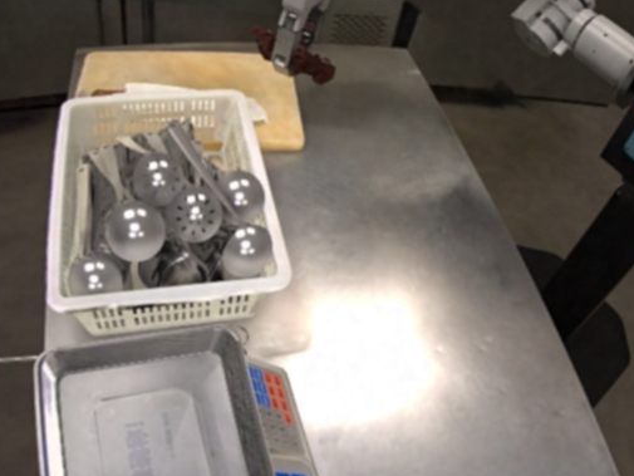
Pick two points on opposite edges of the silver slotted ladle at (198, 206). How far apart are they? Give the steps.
True span: about 7.0 cm
Edge pixels: (181, 237), (208, 189)
Apparent span = sqrt((208 - 181)^2 + (237 - 189)^2) = 55 px
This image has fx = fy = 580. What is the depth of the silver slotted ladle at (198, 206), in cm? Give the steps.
Depth = focal length * true span / apparent span = 580 * 7.0 / 55 = 73.8 cm
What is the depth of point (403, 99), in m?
1.23
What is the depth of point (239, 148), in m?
0.92
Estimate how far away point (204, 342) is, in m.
0.65
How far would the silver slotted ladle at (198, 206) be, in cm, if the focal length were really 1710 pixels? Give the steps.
Depth = focal length * true span / apparent span = 1710 * 7.0 / 55 = 217.6 cm
